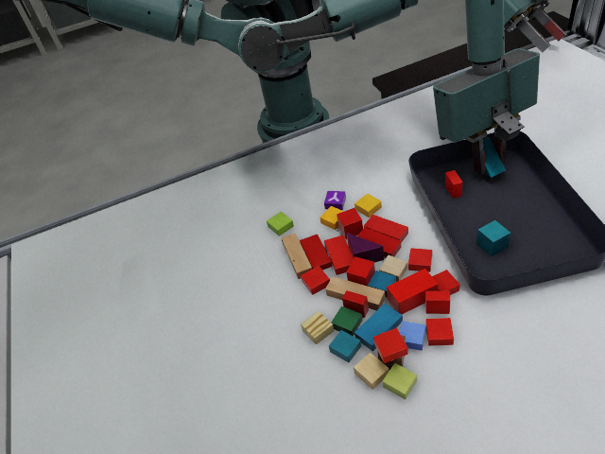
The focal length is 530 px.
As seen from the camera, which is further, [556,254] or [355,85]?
[355,85]

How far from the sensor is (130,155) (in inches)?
93.34

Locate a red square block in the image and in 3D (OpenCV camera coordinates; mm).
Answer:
(442,333), at (167, 126, 636)

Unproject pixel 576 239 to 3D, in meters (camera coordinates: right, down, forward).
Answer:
(0.368, 0.017, 0.718)

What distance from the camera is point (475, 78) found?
2.369 ft

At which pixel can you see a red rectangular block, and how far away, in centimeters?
[394,227], 77.0 centimeters

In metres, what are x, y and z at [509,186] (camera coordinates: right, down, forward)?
(0.312, -0.061, 0.808)

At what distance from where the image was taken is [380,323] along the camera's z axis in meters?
0.66

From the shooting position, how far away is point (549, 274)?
2.181 ft

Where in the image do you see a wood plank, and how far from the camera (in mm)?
[296,261], 752 mm

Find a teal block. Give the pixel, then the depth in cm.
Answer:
(494,161), 81.2 cm

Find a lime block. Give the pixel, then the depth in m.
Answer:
(396, 376), 0.605 m

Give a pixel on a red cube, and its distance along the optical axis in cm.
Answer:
(362, 266), 70.8 cm

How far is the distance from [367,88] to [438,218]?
1.83m

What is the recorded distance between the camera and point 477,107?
0.73m

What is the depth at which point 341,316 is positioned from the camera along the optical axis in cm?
67.5

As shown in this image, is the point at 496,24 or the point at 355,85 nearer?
the point at 496,24

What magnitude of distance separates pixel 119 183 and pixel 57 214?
0.887 feet

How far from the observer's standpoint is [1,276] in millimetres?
876

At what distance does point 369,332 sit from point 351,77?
2.08 meters

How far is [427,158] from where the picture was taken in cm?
85.3

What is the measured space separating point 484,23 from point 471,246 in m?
0.29

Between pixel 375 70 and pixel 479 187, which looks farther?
pixel 375 70
